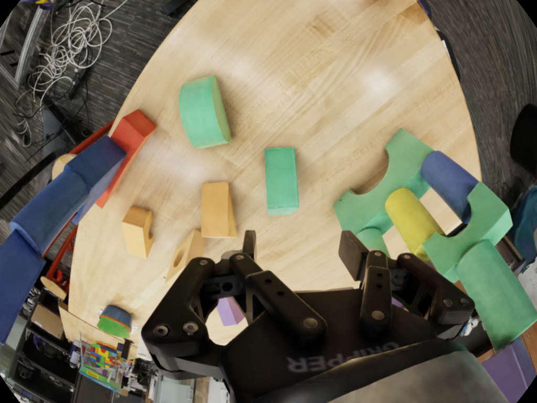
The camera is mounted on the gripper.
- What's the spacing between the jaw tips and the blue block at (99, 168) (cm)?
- 19.9 centimetres.
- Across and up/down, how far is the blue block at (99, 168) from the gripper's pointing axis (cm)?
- Left by 18.8 centimetres / up by 5.6 centimetres.
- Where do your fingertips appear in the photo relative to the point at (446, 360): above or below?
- Above.
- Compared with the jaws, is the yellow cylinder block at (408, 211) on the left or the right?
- Right.
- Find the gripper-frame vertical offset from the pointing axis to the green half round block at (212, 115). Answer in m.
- Up by 0.097 metres.
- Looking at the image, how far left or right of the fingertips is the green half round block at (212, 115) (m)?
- Left by 0.074 metres.
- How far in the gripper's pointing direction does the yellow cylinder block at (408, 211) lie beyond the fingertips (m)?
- 0.018 metres.
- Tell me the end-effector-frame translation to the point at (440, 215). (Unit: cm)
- Right by 32.2 centimetres / down by 5.0 centimetres / forward by 15.8 centimetres.
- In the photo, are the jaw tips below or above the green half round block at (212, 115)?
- Below.
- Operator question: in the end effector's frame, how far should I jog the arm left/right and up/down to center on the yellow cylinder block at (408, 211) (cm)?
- Right by 11.3 centimetres / up by 1.2 centimetres.
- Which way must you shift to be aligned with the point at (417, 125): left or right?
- Right.
